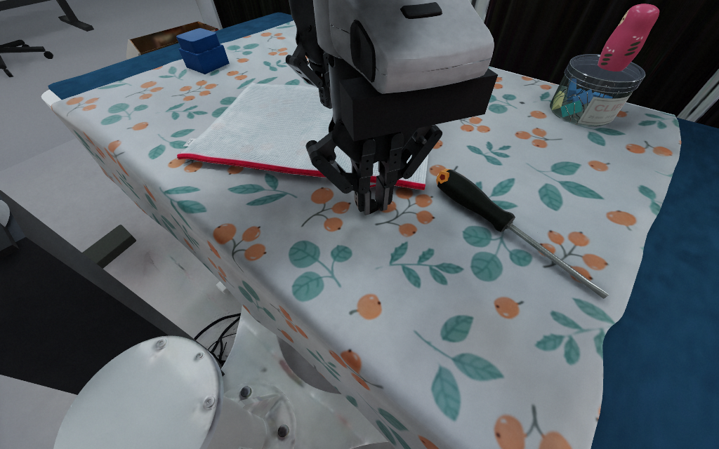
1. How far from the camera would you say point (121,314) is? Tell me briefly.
Somewhere near 476 mm.
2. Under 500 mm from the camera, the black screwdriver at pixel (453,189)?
Yes.
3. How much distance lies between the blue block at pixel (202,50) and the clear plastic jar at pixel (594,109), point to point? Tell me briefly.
Best guess: 688 mm.
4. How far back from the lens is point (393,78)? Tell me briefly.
Estimated at 144 mm.
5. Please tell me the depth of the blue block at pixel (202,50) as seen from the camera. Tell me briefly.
It's about 575 mm away.
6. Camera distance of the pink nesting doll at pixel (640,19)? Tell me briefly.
Its depth is about 371 mm.
